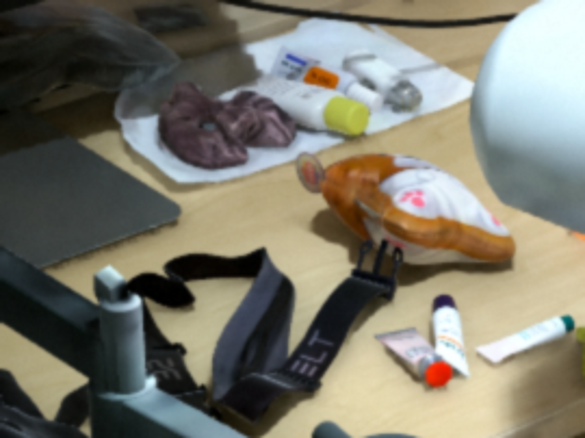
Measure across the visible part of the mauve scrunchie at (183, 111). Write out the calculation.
Actual size ≈ 9.8 cm
Opposite edges: (158, 118), (294, 140)
Size in pixels = √((294 - 158)² + (140 - 118)²) = 138 px
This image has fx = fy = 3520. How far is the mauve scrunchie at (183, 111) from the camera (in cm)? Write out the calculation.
Depth = focal length · actual size / size in pixels = 3520 · 9.8 / 138 = 250.0 cm
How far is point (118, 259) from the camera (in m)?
2.39
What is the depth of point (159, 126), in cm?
252.0
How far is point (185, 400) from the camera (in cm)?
221.5
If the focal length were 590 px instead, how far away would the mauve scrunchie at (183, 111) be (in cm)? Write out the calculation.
Depth = focal length · actual size / size in pixels = 590 · 9.8 / 138 = 41.9 cm
